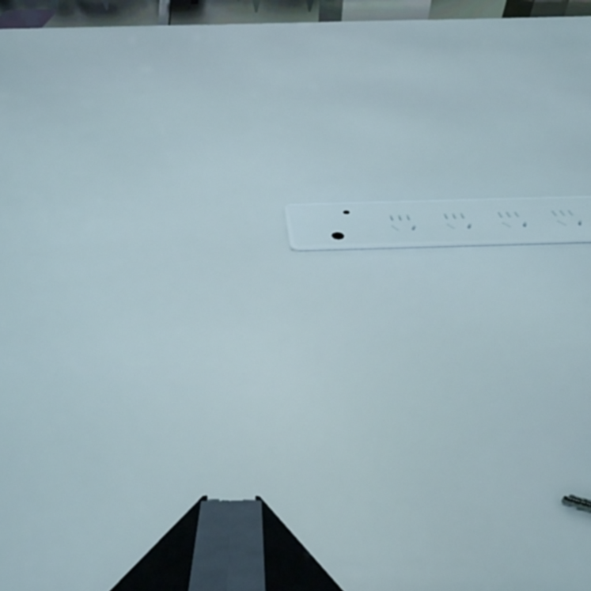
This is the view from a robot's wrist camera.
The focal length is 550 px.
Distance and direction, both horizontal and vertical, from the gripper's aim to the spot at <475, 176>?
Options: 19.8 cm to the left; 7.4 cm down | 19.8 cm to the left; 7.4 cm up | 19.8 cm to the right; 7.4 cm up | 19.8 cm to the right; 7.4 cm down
19.8 cm to the right; 7.4 cm up
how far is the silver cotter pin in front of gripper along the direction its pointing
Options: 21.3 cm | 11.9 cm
11.9 cm
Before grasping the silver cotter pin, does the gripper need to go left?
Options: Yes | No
No
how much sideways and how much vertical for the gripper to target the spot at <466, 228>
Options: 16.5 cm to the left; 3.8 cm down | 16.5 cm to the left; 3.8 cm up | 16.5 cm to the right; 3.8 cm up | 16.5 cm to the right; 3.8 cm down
16.5 cm to the right; 3.8 cm up
